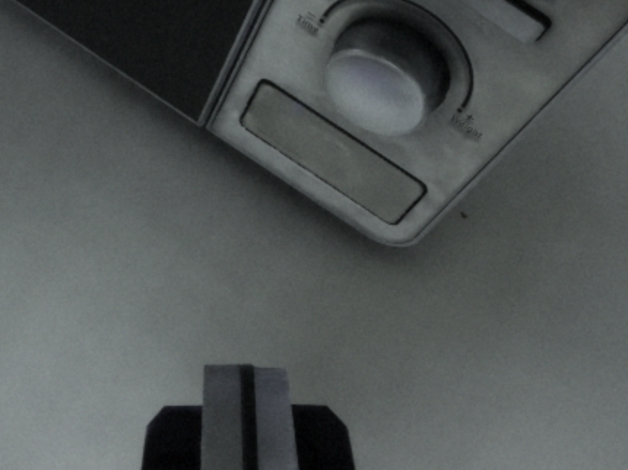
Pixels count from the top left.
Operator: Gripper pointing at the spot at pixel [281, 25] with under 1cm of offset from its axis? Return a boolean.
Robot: false
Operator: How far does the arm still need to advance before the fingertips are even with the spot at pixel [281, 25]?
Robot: 17.2cm from the fingertips.
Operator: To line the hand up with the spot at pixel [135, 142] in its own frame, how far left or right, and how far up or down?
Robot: Move the gripper 3.0cm to the left and 3.7cm down.
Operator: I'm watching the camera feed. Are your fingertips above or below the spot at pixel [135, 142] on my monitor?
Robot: The fingertips appear below the spot at pixel [135, 142] in the image.
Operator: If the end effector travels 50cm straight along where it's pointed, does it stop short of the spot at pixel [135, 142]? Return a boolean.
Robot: false
